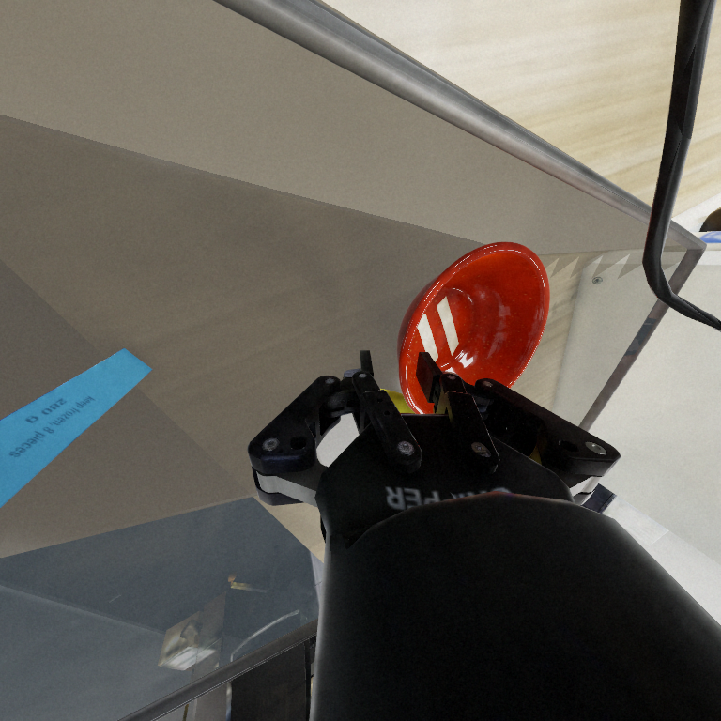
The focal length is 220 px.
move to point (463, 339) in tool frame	93 millimetres right / 11 millimetres down / 77 millimetres forward
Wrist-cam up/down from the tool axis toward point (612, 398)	down
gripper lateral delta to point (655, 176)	340 millimetres right
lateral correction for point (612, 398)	right
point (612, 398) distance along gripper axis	102 millimetres
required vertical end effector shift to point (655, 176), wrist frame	162 millimetres up
